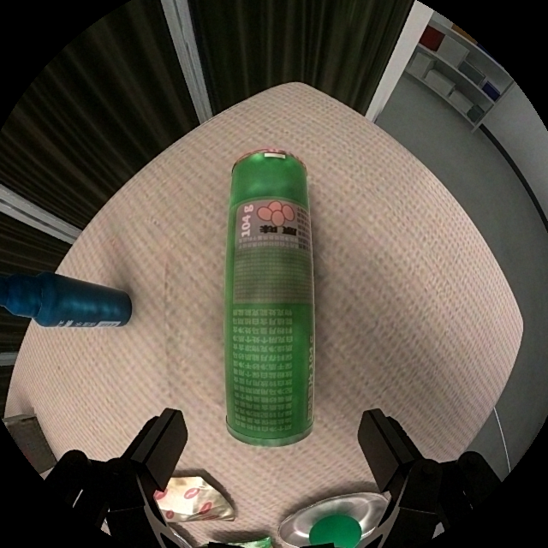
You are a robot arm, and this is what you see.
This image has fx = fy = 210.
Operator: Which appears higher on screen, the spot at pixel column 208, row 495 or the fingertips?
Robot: The fingertips
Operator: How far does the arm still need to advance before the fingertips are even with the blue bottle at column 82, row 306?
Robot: 2.9 centimetres
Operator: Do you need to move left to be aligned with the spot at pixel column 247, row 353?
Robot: Yes
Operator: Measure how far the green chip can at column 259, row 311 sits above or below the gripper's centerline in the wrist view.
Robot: Up: 4.8 centimetres
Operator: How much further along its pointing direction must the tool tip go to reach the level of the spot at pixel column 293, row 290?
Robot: 4.3 centimetres
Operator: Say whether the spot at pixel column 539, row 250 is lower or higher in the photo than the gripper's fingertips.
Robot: Higher
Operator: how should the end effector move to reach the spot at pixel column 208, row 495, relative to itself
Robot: Left: 6.7 centimetres, then down: 16.0 centimetres, then forward: 2.9 centimetres
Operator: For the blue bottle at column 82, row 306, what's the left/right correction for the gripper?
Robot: Left: 14.0 centimetres
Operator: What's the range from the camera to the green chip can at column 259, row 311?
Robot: 11.8 centimetres
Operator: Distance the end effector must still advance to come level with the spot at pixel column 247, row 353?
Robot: 3.2 centimetres
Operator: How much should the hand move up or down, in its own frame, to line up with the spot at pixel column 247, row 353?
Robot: Up: 2.4 centimetres
